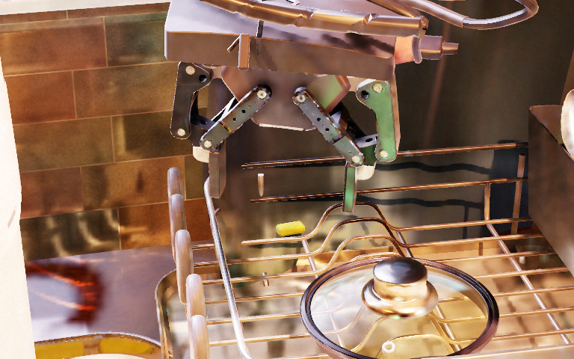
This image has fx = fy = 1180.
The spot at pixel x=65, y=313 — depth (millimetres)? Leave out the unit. 1057
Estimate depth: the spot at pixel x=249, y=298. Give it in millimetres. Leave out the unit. 983
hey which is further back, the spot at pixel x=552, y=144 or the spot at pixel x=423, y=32 spot at pixel x=552, y=144
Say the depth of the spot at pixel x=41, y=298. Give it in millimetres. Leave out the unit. 1079
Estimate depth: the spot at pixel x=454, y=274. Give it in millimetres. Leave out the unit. 965
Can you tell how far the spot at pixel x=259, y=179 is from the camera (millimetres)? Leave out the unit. 1057
